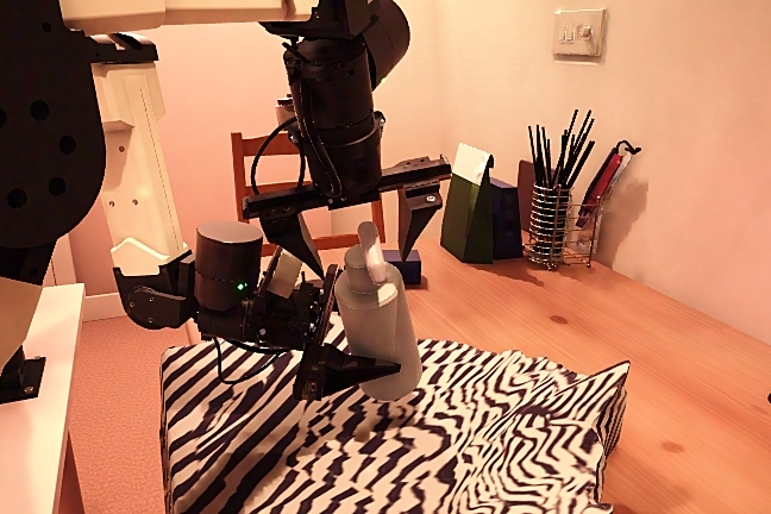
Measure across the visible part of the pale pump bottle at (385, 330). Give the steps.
Actual span ≈ 6.6 cm
Edges: (346, 340), (412, 324)
Span in pixels = √((412 - 346)² + (340 - 324)²) = 68 px
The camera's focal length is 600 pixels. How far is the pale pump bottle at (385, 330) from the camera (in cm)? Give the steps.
Distance = focal length · actual span / span in pixels = 600 · 6.6 / 68 = 58.2 cm
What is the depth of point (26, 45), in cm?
17.0
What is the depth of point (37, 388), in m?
0.662
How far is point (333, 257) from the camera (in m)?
1.159
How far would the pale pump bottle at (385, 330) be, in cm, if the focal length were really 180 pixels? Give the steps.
Distance = focal length · actual span / span in pixels = 180 · 6.6 / 68 = 17.5 cm
